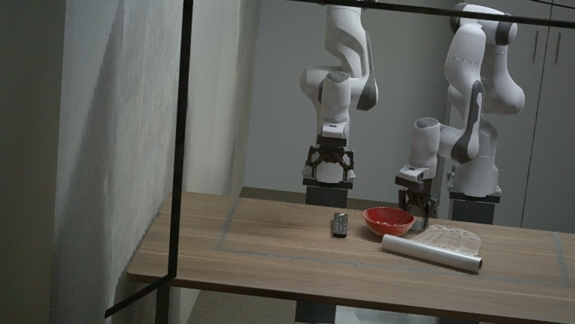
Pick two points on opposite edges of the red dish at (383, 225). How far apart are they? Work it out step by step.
Actual span ~ 15.4 cm
Edge pixels: (364, 221), (414, 221)
Span in the image = 414 - 364 = 50 px
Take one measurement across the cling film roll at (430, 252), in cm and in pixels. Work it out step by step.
Actual span ~ 31.7 cm
Edge pixels: (381, 240), (482, 265)
Span in the image = sqrt((482 - 381)**2 + (265 - 240)**2) = 104 px
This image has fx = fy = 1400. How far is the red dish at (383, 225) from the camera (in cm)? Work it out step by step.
Distance = focal length * actual span / span in the image = 1400 * 15.4 / 50 = 431.2 cm
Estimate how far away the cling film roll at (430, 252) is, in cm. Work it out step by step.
Distance = focal length * actual span / span in the image = 1400 * 31.7 / 104 = 426.7 cm
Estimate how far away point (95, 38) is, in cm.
321.5
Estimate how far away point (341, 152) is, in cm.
430.7
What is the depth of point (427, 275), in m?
4.065
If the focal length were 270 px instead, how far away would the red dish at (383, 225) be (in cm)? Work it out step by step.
Distance = focal length * actual span / span in the image = 270 * 15.4 / 50 = 83.2 cm
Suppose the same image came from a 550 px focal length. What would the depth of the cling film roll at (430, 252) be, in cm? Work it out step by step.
Distance = focal length * actual span / span in the image = 550 * 31.7 / 104 = 167.6 cm
